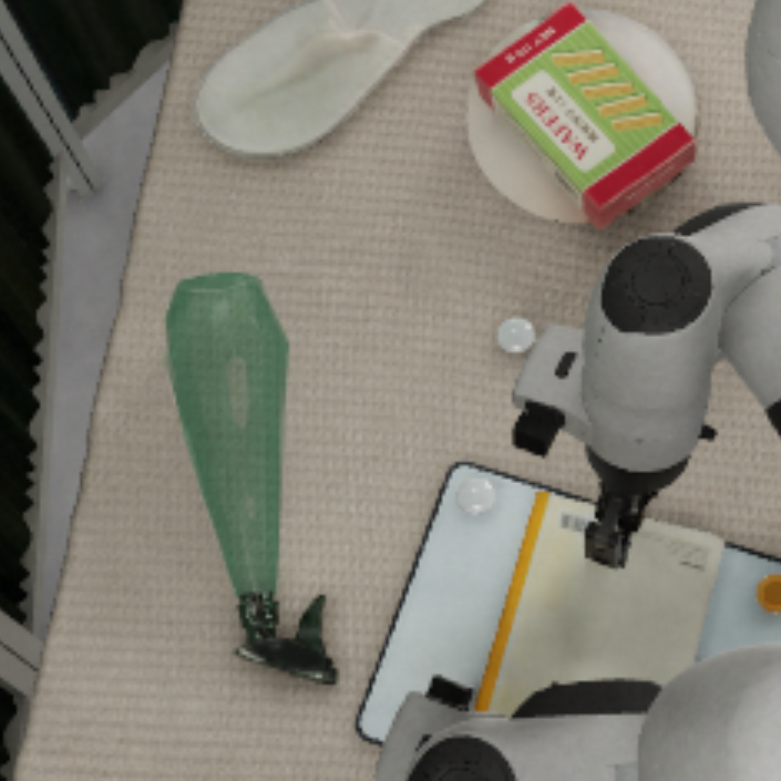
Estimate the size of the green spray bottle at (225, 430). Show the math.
Real size ≈ 22.0 cm
Edges: (225, 273), (225, 564)
Apparent size = 564 - 273 = 291 px
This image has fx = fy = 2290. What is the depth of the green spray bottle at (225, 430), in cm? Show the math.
Depth = focal length · real size / apparent size = 2290 · 22.0 / 291 = 173.1 cm
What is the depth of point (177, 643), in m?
1.73
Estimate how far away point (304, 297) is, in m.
1.82
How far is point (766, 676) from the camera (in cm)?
108.1
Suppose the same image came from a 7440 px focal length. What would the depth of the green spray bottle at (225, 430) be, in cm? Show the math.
Depth = focal length · real size / apparent size = 7440 · 22.0 / 291 = 562.5 cm
